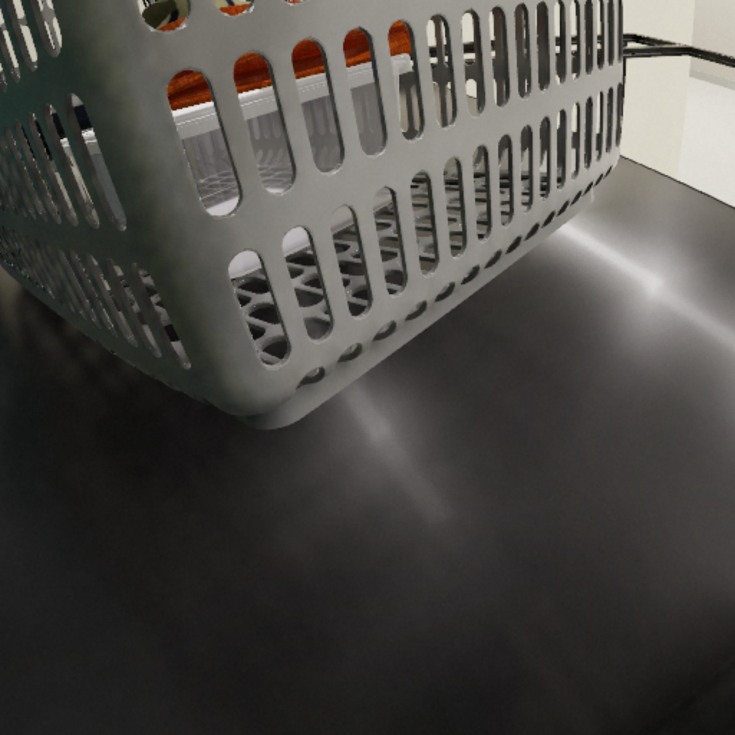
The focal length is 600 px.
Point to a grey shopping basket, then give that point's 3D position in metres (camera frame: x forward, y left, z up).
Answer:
[141,131], at (0.106, 0.045, 0.046)

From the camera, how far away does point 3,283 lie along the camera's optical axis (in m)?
0.396

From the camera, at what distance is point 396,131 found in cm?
14.8

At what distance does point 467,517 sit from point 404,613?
0.047 metres

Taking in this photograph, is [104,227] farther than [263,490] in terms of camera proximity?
No

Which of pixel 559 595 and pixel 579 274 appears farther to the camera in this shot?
pixel 579 274

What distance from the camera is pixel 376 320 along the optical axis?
6.72 inches

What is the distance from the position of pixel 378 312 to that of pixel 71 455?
0.581 feet

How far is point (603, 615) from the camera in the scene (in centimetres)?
18.3

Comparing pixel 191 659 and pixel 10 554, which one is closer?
pixel 191 659

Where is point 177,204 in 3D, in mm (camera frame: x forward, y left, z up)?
(117, 40, 33)

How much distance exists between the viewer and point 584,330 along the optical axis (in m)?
0.307

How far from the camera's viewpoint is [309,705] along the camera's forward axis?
168 mm

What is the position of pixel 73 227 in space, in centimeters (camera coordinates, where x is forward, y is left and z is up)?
(14.6, 8.0, 3.6)

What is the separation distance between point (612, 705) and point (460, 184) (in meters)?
0.171

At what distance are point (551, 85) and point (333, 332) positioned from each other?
126mm

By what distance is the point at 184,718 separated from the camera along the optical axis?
0.164 m

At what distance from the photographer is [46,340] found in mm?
333
